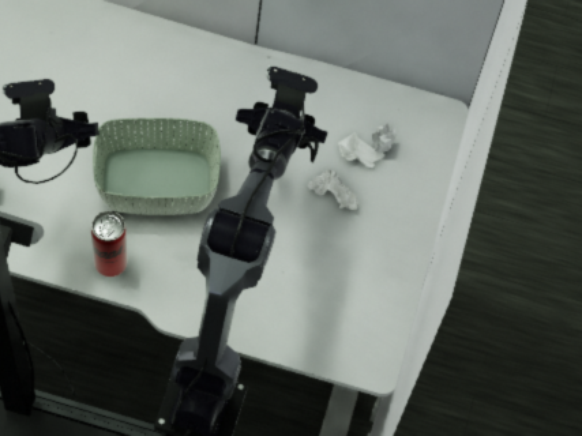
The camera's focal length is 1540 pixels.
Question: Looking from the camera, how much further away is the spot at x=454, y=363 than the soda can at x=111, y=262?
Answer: 0.84 metres

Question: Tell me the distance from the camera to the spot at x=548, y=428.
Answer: 3.33 metres

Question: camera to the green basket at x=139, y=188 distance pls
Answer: 2.67 metres

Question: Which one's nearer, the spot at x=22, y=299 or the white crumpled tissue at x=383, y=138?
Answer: the white crumpled tissue at x=383, y=138

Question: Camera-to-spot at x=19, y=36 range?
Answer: 2.80 metres

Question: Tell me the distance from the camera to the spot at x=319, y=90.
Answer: 2.80 metres

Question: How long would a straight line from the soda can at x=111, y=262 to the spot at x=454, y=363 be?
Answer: 1.10 metres

